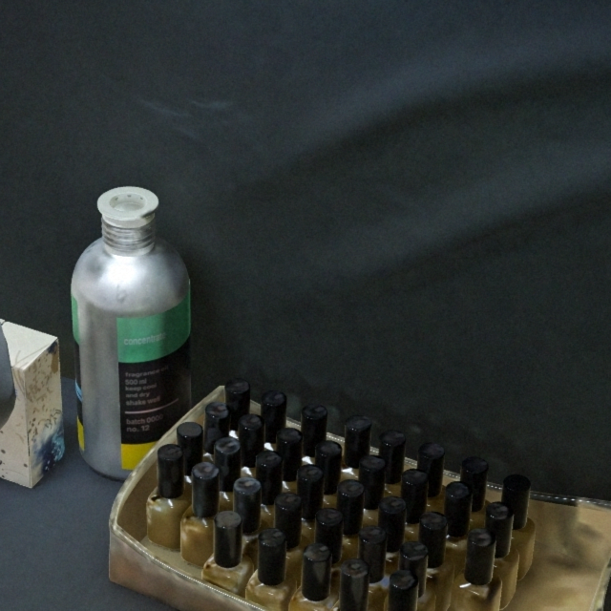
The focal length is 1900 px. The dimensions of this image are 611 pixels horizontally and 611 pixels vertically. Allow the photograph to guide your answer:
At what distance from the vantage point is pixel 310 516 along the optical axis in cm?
108.7

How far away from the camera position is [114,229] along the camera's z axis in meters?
1.092

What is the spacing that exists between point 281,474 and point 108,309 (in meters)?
0.138

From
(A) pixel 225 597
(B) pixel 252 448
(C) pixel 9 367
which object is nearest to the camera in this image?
(C) pixel 9 367

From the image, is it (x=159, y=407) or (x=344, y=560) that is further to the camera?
(x=159, y=407)

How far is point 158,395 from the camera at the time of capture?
1.137 m

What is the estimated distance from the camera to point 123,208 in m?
1.104

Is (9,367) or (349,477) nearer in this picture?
(9,367)

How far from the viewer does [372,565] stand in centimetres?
103.8

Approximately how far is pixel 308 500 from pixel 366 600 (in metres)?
0.083

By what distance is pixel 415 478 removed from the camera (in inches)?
42.37

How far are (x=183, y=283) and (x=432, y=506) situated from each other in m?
0.196

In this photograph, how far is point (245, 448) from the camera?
1.119m

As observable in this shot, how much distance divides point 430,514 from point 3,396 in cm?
37.6

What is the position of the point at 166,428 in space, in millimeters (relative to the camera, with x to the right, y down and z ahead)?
(-84, 75, 1154)

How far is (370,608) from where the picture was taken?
1031 millimetres

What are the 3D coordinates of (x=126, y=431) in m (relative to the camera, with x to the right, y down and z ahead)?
(-0.108, 0.076, 1.146)
